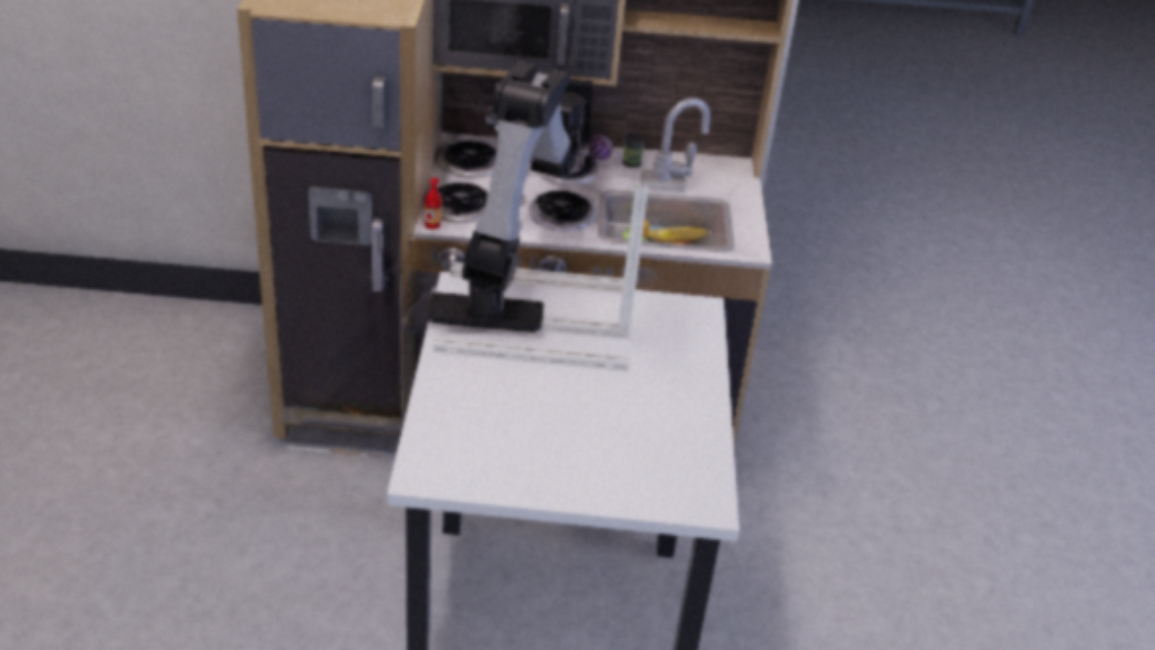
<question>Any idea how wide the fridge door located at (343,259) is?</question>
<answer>Approximately 25 cm.</answer>
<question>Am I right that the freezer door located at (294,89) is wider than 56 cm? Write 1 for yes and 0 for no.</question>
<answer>0</answer>
